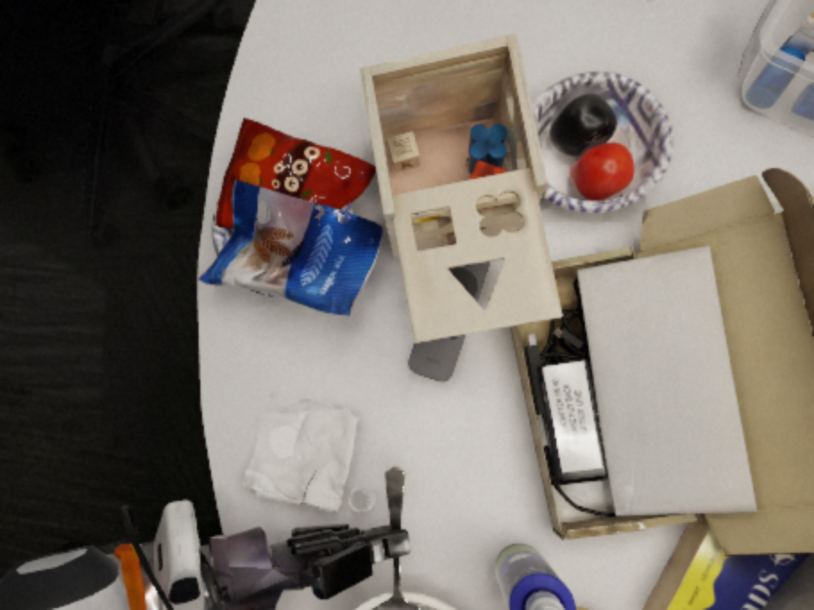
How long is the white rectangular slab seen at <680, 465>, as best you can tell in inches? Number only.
9.2
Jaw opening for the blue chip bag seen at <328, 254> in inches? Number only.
4.0
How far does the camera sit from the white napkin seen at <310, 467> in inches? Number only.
25.6
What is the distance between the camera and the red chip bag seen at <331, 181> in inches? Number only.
25.0
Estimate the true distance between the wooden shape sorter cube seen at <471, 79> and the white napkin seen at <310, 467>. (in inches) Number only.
16.3
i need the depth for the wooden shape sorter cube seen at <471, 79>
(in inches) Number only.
23.3
